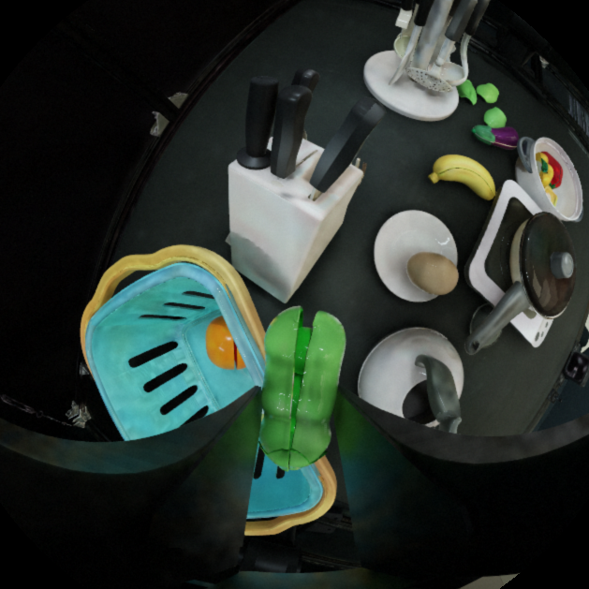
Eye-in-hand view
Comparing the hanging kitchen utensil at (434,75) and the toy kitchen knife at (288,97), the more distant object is the hanging kitchen utensil.
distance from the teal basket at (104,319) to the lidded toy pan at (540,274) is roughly 16.5 inches
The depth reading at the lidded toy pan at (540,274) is 6.3 inches.
